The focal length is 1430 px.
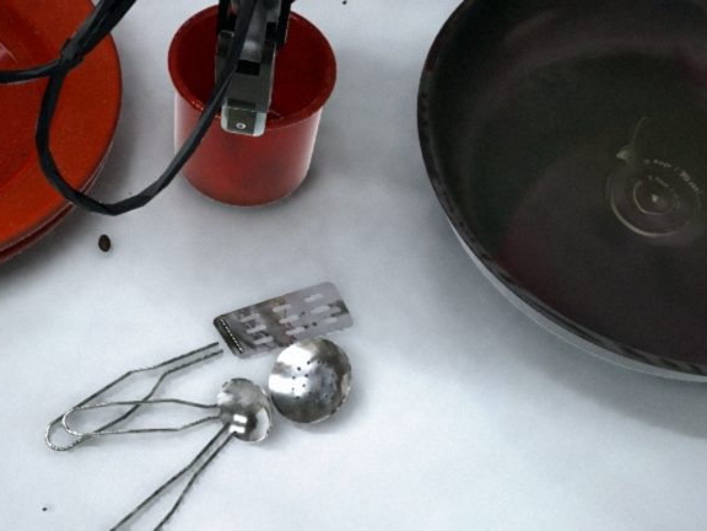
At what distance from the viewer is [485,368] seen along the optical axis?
78.4cm

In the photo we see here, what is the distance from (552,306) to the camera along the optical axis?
80.9 centimetres

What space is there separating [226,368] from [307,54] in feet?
0.604

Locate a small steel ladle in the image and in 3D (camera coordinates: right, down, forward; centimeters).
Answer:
[238, 413], at (-5.9, 7.6, 74.2)

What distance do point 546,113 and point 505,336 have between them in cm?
16.7

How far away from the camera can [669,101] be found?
2.984 ft

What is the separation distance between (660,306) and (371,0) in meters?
0.277

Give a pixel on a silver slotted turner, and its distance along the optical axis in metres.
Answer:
[228,328], 0.771 metres

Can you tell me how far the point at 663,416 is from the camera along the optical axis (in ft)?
2.565

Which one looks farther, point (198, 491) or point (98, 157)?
point (98, 157)

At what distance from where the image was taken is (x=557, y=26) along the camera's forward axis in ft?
3.003

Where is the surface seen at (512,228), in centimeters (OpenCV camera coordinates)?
(9.3, -2.2, 83.7)

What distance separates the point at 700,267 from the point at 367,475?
24.5 centimetres

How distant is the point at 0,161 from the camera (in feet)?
2.636

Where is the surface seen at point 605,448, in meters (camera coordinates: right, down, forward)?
(0.135, 0.098, 0.766)

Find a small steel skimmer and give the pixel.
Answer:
[285, 384]

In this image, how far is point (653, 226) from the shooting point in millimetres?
851

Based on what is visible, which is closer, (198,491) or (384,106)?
(198,491)

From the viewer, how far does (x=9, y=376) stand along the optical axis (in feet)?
2.434

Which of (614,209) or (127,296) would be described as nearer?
(127,296)
